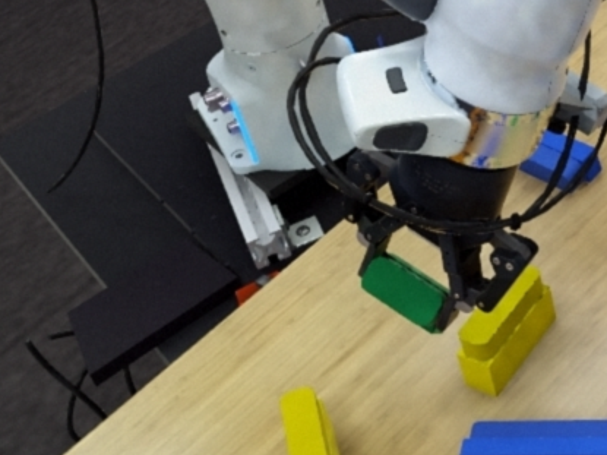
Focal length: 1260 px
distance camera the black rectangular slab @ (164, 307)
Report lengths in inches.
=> 51
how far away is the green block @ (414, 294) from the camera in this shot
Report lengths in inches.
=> 35
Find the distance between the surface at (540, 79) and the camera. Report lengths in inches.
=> 28
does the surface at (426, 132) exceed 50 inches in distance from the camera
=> No
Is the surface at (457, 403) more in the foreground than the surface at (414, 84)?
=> No
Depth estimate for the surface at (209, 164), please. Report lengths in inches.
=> 58
